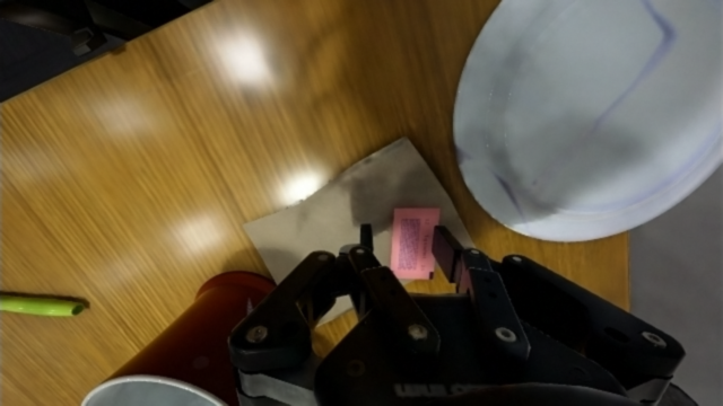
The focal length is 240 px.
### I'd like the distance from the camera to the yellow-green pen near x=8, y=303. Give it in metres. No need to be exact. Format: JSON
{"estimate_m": 0.20}

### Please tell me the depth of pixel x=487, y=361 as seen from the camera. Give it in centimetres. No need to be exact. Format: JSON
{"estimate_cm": 7}

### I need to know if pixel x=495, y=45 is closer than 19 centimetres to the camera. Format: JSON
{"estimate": true}

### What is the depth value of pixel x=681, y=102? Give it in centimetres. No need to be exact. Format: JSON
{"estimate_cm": 14}

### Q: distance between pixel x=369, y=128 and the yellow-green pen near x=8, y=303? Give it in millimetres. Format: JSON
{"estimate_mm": 343}

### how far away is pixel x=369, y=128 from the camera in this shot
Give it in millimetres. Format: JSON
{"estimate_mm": 162}

